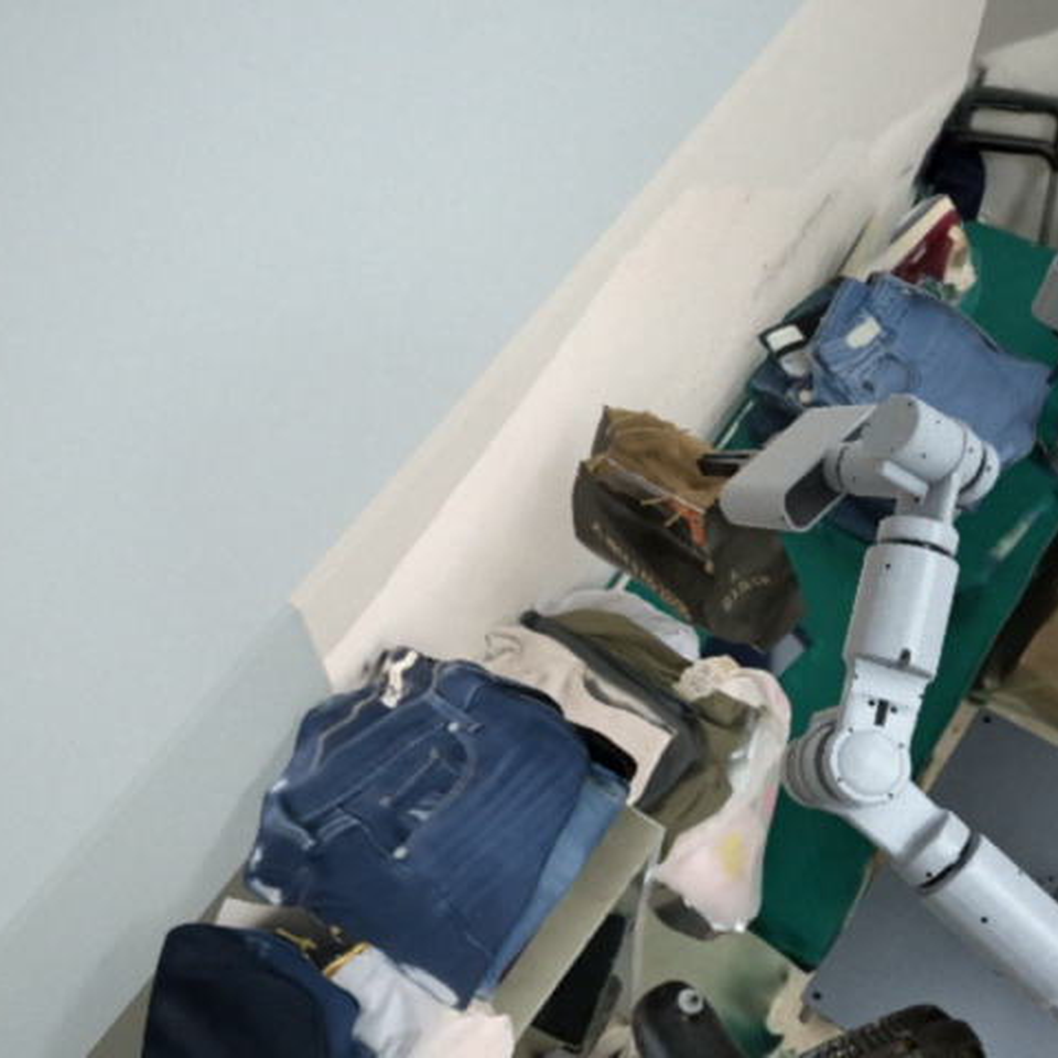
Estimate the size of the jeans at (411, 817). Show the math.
Real size ≈ 28.5 cm
Endpoints: (342, 942), (491, 676)
Size in the image = √((491 − 342)² + (942 − 676)²) = 305 px
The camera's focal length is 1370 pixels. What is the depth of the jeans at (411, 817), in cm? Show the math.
Depth = focal length × real size ÷ size in the image = 1370 × 28.5 ÷ 305 = 128.0 cm
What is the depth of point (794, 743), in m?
1.182
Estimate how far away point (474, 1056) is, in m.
1.197
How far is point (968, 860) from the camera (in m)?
1.088
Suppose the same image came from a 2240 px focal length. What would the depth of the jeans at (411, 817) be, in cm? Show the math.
Depth = focal length × real size ÷ size in the image = 2240 × 28.5 ÷ 305 = 209.3 cm
